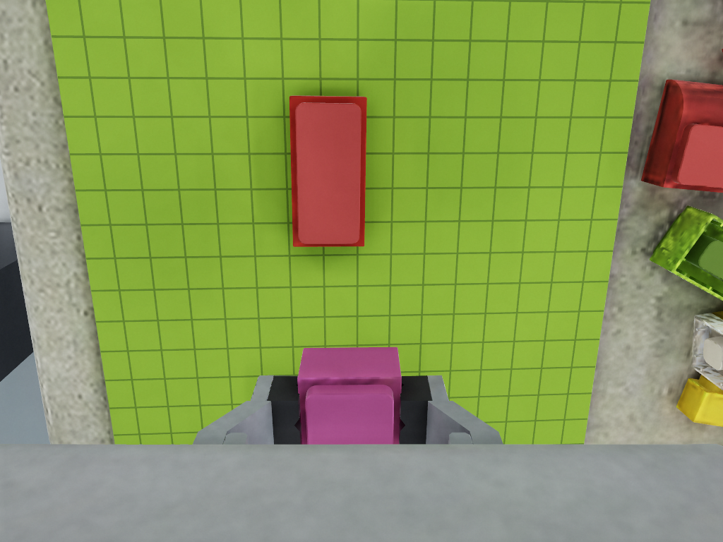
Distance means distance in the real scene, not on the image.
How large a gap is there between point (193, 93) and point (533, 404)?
23.1cm

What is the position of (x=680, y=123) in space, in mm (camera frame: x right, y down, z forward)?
(143, -66, 249)

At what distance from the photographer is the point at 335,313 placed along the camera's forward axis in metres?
0.277

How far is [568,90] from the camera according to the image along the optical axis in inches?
9.87

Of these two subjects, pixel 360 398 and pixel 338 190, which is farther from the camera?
pixel 338 190

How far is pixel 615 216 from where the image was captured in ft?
0.888

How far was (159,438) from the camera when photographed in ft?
0.959

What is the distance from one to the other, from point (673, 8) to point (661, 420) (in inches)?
8.61

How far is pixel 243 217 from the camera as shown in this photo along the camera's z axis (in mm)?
259

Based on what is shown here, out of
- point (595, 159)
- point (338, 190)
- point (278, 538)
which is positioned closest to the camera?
point (278, 538)

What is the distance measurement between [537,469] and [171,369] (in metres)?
0.206

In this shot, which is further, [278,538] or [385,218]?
[385,218]

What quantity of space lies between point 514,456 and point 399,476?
0.091 ft

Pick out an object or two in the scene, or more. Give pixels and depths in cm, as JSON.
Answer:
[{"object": "red toy brick", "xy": [315, 221], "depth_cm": 23.8}]

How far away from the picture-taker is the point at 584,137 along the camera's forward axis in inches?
10.15

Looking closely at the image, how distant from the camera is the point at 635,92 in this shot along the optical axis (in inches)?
9.96

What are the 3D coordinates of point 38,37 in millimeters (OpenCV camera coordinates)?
(-138, -100, 238)

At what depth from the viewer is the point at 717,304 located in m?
0.300
